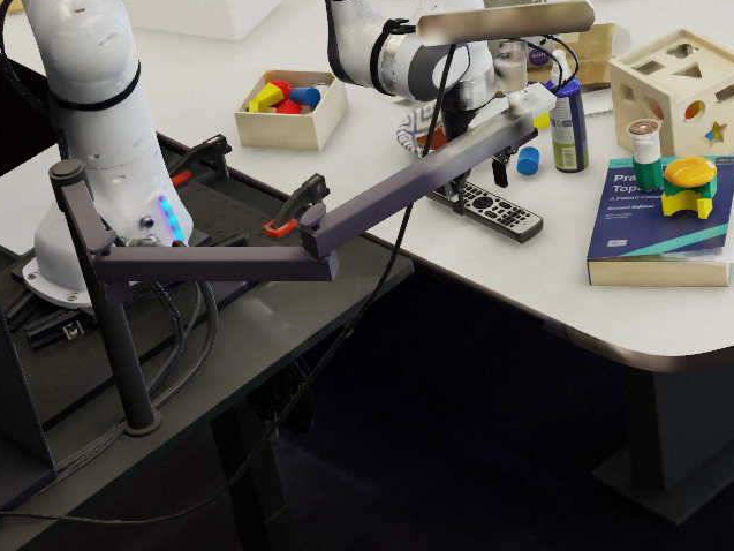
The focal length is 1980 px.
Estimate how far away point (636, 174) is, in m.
2.70
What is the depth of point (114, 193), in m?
2.43
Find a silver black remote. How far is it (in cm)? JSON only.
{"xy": [506, 225], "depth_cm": 273.4}
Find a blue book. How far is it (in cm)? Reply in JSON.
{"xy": [682, 242], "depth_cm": 258.2}
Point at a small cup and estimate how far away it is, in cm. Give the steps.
Pixel: (643, 134)
Edge pixels: (643, 119), (643, 163)
Apparent size = 163 - 119 = 44 px
True size ~ 6.1 cm
Distance = focal length * true size / apparent size = 1980 * 6.1 / 44 = 274.5 cm
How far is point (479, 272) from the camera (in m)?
2.69
